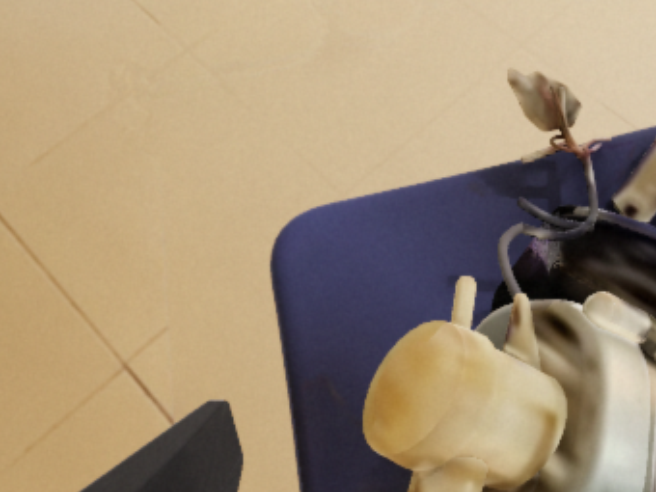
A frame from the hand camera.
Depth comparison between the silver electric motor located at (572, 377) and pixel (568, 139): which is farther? pixel (568, 139)
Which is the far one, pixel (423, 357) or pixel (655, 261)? pixel (655, 261)
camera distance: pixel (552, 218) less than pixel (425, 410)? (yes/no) no
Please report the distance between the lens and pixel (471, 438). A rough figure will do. about 16 centimeters
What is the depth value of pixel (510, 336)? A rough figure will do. about 19 centimeters
